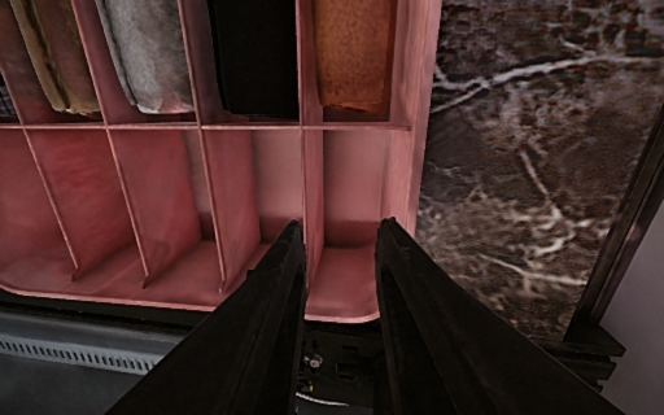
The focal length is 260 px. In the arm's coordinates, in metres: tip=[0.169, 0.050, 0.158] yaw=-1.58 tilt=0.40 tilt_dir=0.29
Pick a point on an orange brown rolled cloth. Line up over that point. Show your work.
Orange brown rolled cloth: at (354, 55)
Spot straight below the gripper: (355, 164)
Offset right in the image ≈ 0.000 m
Offset up in the image ≈ 0.068 m
Image right, in the arm's axes = (cos(yaw), sin(yaw)) = (cos(-1.58), sin(-1.58)) = (-0.009, -1.000)
Image up, in the arm's axes = (-sin(yaw), cos(yaw)) = (1.000, -0.009)
Move = offset right · image right + offset up · image up = 0.000 · (-0.009, -1.000) + 0.068 · (1.000, -0.009) = (0.068, -0.001) m
New position = tip + move = (0.169, 0.050) + (0.068, -0.001) = (0.237, 0.049) m
Distance to move = √(0.068² + (-0.001)²) = 0.068 m
Lined up before the move (within 0.02 m)? 0.068 ≥ 0.02, so no
